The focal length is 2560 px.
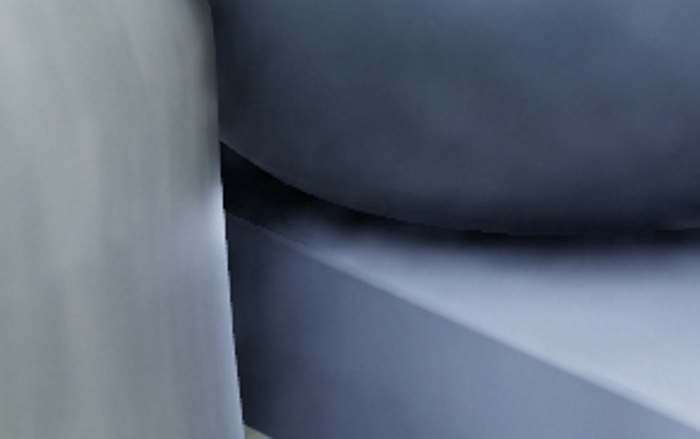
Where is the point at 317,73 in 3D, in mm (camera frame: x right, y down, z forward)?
(-7, -30, 528)

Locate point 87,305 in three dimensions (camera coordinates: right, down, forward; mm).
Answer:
(-48, 16, 473)

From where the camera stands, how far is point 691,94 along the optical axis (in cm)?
51.4

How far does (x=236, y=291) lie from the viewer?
604 mm

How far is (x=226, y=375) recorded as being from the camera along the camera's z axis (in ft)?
1.804

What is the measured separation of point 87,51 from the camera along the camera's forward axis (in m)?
0.465

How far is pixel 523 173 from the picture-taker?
54.0 centimetres

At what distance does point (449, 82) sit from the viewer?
1.693 ft

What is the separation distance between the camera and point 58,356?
18.41 inches

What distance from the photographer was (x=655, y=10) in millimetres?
495

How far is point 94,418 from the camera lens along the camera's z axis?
1.581 ft

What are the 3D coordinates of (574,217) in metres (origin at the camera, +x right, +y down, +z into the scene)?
(0.049, -0.001, 0.558)
